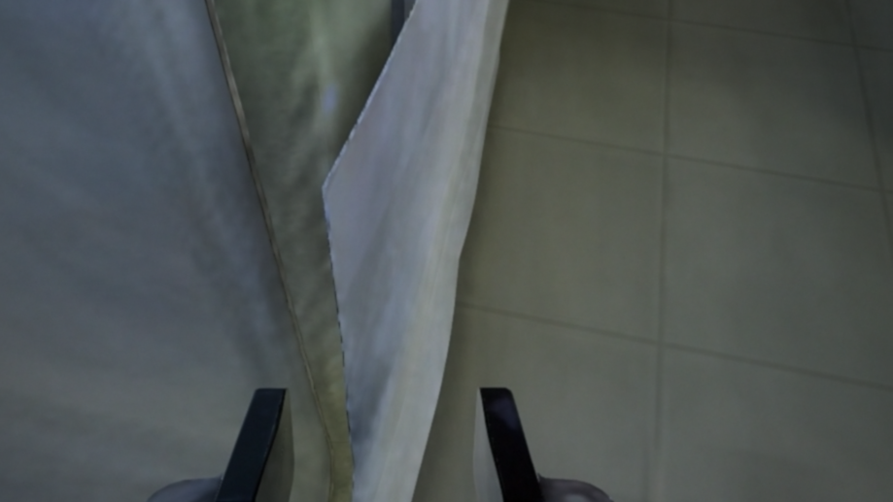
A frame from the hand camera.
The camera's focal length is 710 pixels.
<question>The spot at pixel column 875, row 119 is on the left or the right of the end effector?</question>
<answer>The answer is right.</answer>
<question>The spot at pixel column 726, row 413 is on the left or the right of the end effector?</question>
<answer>The answer is right.</answer>
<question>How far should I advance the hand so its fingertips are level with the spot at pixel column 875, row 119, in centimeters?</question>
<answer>Roughly 25 cm ahead of the tips.</answer>
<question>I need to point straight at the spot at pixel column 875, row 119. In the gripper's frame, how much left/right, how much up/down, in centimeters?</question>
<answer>Aligning the claw with the spot at pixel column 875, row 119 in gripper coordinates takes 26 cm to the right and 2 cm up.</answer>
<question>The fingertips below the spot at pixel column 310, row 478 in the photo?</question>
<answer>No.</answer>
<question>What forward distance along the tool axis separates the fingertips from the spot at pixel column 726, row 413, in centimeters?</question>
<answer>12 cm ahead.</answer>
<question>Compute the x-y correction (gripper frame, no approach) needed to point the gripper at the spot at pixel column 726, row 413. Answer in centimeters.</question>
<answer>Shift 14 cm to the right and 7 cm down.</answer>
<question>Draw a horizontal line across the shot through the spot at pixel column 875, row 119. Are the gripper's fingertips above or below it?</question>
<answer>The gripper's fingertips appear below the spot at pixel column 875, row 119 in the shot.</answer>
